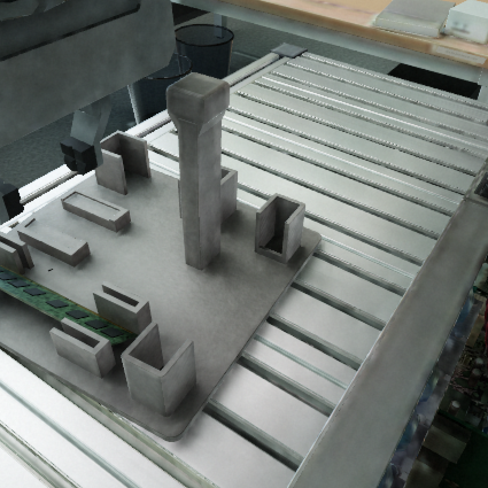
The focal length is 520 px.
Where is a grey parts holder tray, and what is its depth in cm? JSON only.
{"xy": [117, 233], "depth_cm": 42.0}
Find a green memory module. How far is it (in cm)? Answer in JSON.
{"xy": [46, 304], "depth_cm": 34.2}
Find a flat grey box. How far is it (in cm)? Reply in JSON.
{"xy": [425, 20], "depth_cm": 98.1}
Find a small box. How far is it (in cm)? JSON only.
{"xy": [461, 17], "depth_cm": 94.1}
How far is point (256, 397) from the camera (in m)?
0.319
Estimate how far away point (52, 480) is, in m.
0.287
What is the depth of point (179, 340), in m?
0.342
